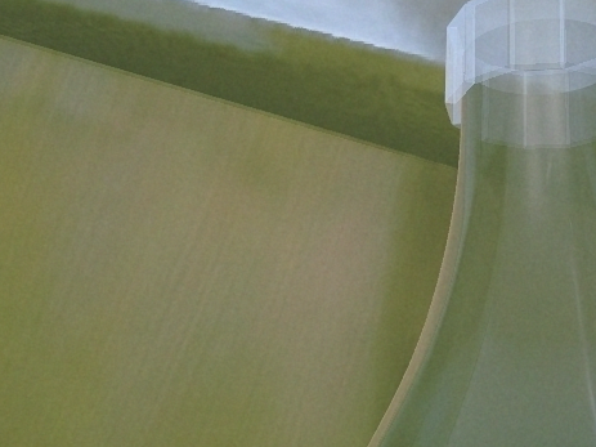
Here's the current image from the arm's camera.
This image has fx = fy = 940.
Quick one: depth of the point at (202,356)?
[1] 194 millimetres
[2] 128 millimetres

[1] 194 millimetres

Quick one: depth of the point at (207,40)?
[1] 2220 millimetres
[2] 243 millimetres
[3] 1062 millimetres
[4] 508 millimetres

[2] 243 millimetres

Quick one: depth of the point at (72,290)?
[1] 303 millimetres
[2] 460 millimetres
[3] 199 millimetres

[3] 199 millimetres

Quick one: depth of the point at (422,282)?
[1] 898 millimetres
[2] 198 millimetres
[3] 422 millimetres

[2] 198 millimetres

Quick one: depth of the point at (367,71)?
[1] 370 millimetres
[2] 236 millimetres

[2] 236 millimetres

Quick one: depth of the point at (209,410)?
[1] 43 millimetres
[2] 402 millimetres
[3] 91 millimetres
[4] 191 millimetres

[4] 191 millimetres

